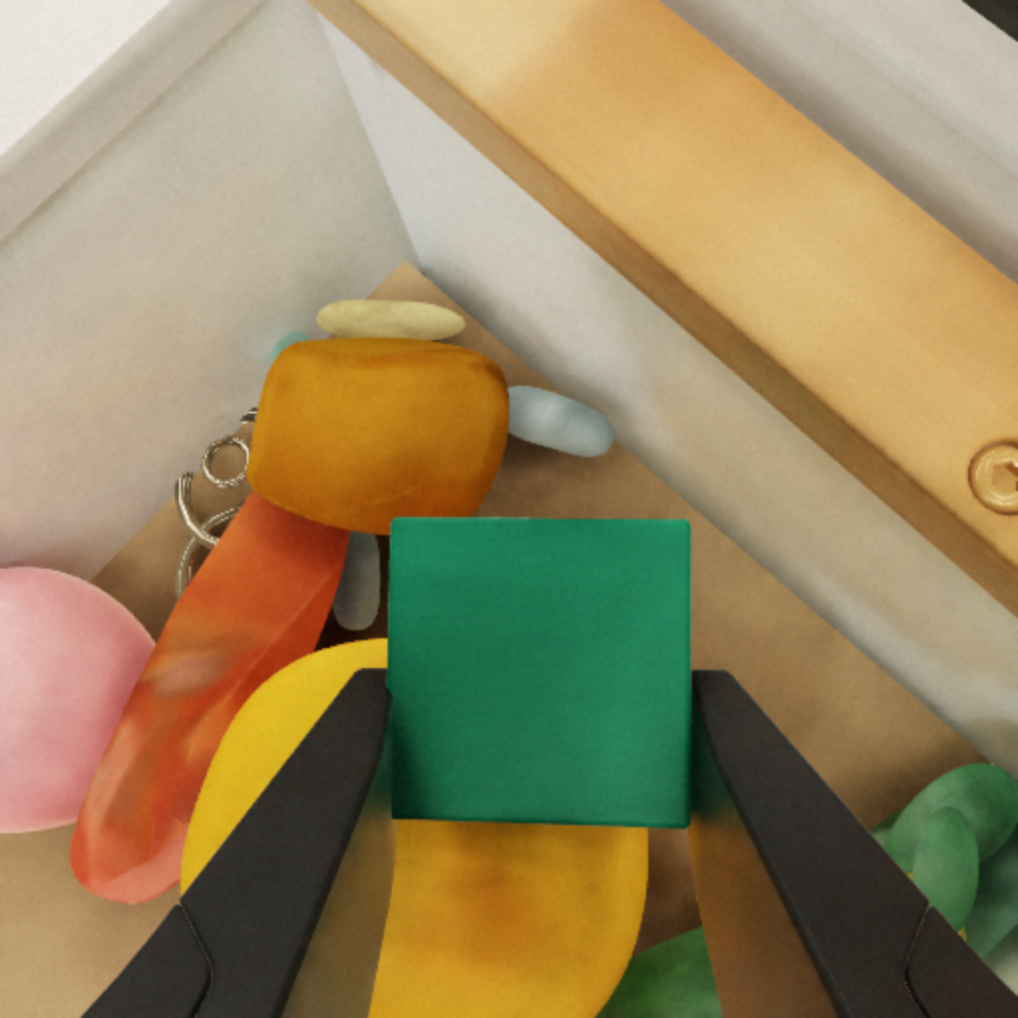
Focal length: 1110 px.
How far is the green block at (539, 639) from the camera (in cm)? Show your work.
Physical size ≈ 2.9 cm
Edge pixels: (537, 823), (541, 519)
Size in the image = √((541 − 537)² + (823 − 519)²) = 304 px
Depth = focal length × physical size / size in the image = 1110 × 2.9 / 304 = 10.6 cm
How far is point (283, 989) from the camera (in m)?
0.074
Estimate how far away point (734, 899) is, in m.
0.094
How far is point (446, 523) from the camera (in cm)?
10.8
